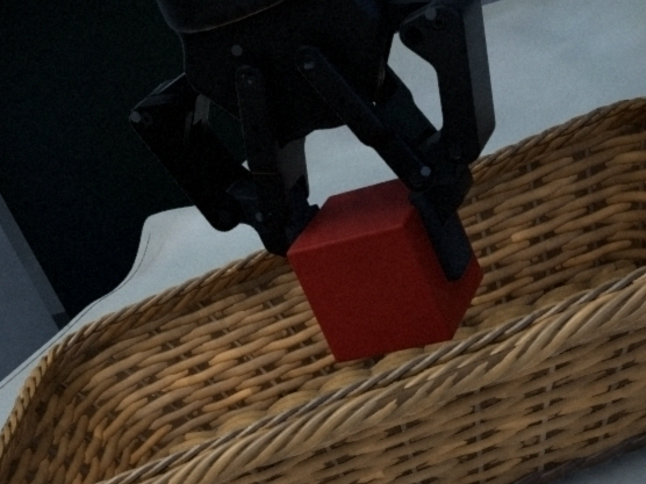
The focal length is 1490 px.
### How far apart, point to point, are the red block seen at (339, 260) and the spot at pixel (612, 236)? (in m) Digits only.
0.142

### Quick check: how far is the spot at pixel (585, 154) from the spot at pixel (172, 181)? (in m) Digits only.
1.055

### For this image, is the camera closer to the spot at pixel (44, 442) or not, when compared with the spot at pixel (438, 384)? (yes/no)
No.

